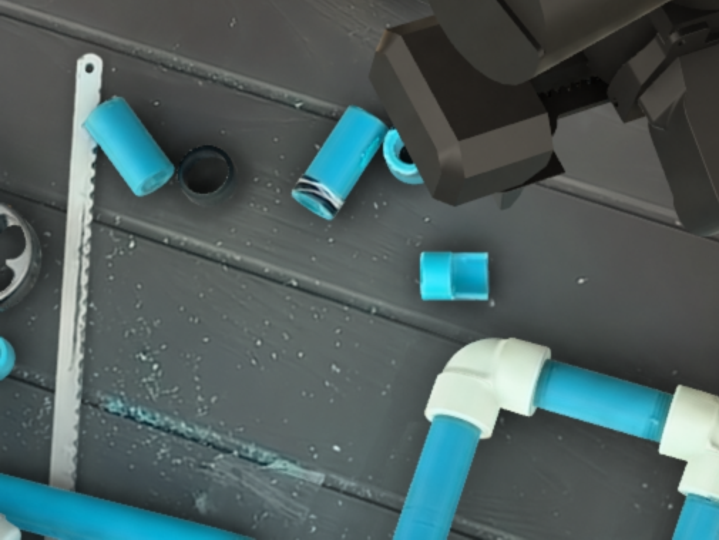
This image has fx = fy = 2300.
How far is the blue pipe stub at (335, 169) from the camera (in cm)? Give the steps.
Physical span ≈ 5.2 cm
Edges: (309, 209), (372, 114)
Apparent span = √((372 - 309)² + (209 - 114)²) = 114 px
Depth = focal length × physical span / apparent span = 2300 × 5.2 / 114 = 104.9 cm
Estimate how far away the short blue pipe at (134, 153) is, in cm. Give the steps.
Physical span ≈ 4.5 cm
Edges: (99, 105), (159, 187)
Apparent span = √((159 - 99)² + (187 - 105)²) = 102 px
Depth = focal length × physical span / apparent span = 2300 × 4.5 / 102 = 101.5 cm
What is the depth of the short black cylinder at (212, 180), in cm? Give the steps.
Physical span ≈ 2.7 cm
Edges: (185, 153), (229, 197)
Apparent span = √((229 - 185)² + (197 - 153)²) = 62 px
Depth = focal length × physical span / apparent span = 2300 × 2.7 / 62 = 100.2 cm
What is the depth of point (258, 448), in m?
1.006
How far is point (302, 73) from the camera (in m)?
1.050
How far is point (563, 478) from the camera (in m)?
0.992
